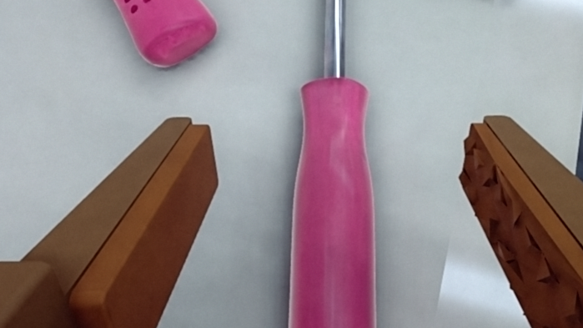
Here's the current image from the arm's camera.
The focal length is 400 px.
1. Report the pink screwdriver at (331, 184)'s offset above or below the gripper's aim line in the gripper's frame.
Down: 0.021 metres.
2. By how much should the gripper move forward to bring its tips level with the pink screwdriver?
0.021 metres.
